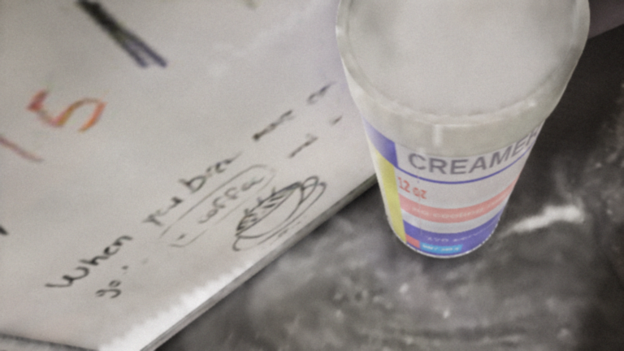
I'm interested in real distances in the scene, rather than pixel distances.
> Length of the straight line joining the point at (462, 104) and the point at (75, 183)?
about 15.0 cm
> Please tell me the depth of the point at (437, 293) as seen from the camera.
about 34.5 cm
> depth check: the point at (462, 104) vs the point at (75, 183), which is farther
the point at (75, 183)
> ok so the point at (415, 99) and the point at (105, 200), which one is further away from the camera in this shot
the point at (105, 200)
